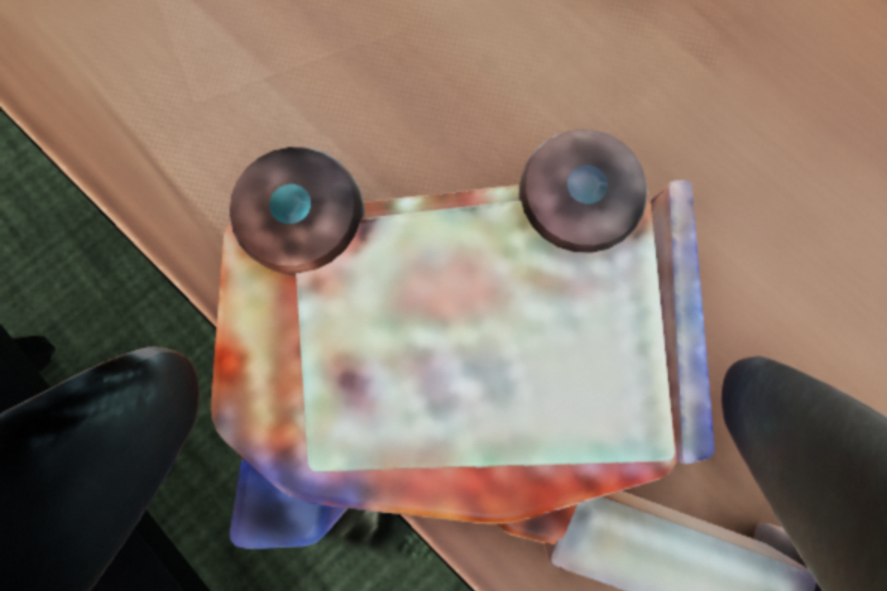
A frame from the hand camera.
> Gripper tips nearest to the spot at pixel (688, 120) or the spot at pixel (730, 27)?
the spot at pixel (688, 120)
> To center the spot at pixel (509, 47) on the gripper's axis, what sideways and vertical motion is required? (in inches)
right 0.4 inches, up 2.2 inches
> Along the approach direction, how far is the spot at pixel (509, 47) past the fingertips? (in inches)
3.0 inches
